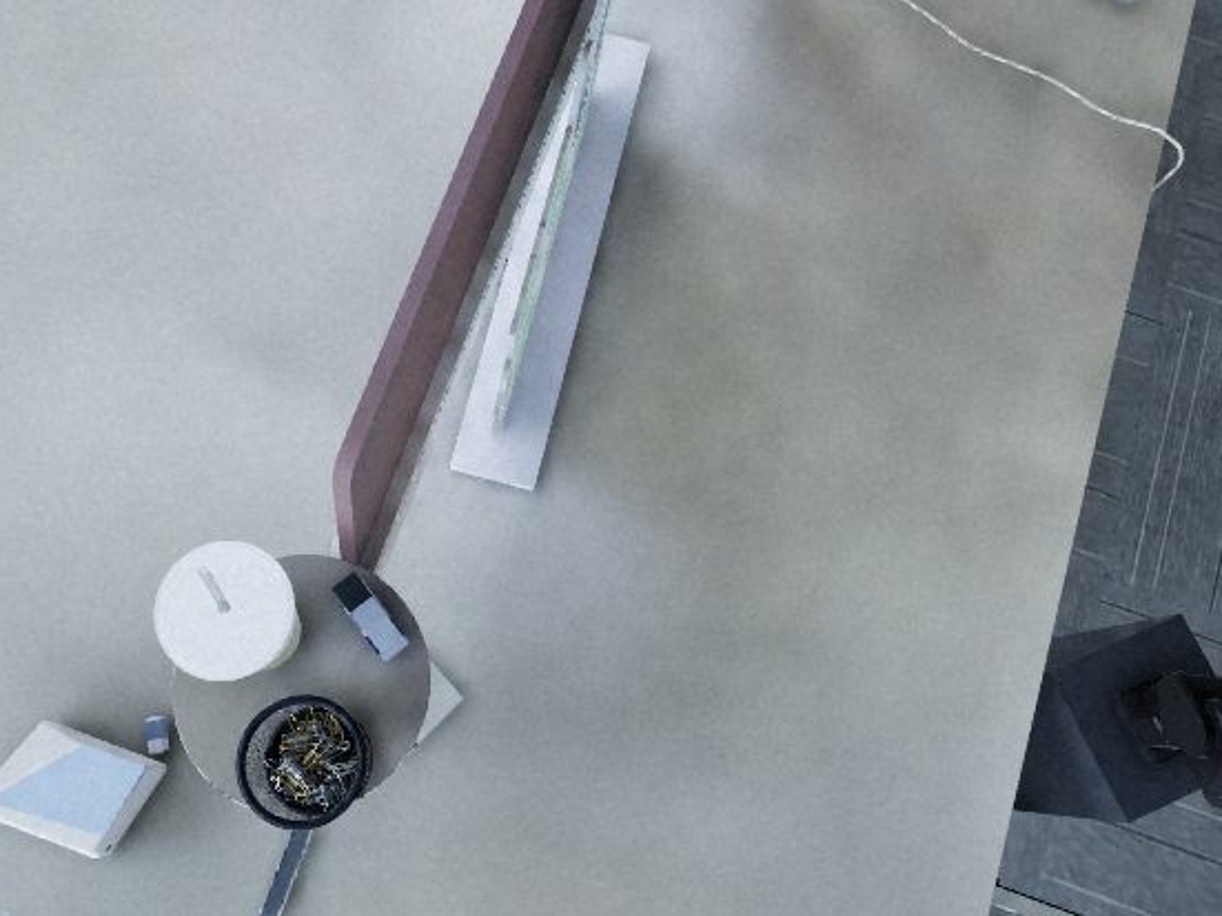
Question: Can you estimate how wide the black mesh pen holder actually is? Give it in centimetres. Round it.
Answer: 9

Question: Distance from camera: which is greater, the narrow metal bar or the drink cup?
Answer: narrow metal bar

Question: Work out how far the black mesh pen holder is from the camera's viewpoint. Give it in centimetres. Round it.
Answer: 84

